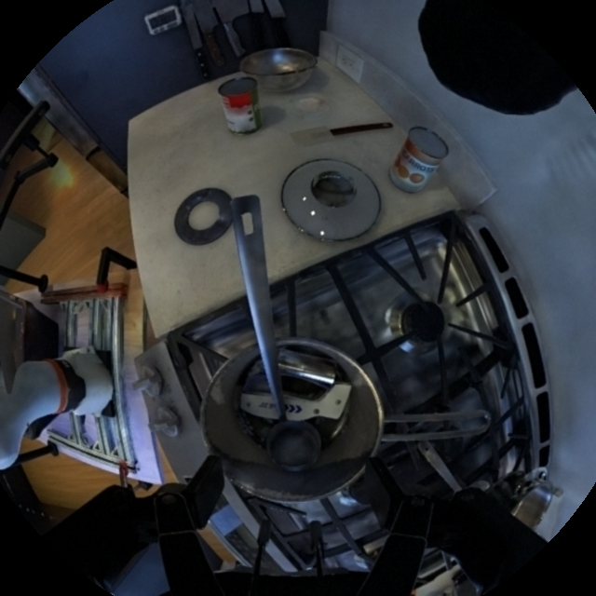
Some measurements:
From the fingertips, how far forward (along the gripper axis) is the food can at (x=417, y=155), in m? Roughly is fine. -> About 0.17 m.
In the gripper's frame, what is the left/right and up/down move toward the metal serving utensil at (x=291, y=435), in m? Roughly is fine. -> 0.01 m to the left; 0.07 m down.
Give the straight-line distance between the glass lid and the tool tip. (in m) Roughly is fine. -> About 0.36 m.
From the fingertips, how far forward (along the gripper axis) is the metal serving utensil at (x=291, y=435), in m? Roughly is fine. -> About 0.18 m.
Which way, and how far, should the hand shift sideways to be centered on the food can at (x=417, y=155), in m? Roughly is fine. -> 0.19 m to the right.
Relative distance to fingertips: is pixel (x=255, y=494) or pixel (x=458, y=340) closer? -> Pixel (x=255, y=494).
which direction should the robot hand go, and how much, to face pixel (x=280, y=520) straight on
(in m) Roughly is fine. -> 0.03 m to the left; 0.29 m down.
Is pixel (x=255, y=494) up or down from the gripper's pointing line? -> Down.
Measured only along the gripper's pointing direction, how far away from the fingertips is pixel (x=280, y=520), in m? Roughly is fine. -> About 0.23 m.
